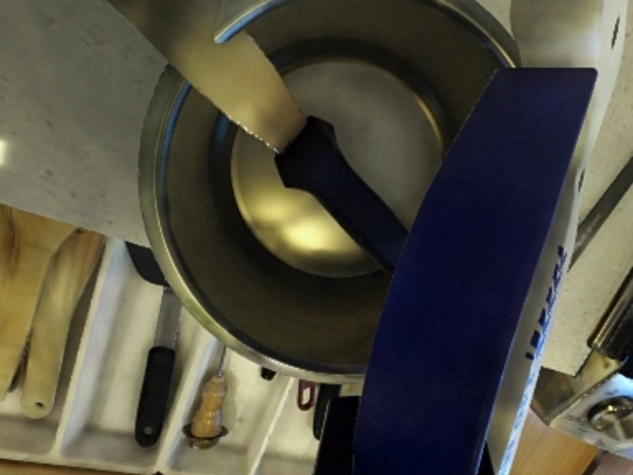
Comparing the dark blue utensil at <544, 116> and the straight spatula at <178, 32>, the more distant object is the straight spatula.
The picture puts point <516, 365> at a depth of 78 millimeters.
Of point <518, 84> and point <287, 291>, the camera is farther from point <287, 291>.
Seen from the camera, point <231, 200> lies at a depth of 265 millimeters.
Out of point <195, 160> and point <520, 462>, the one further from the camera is point <520, 462>.
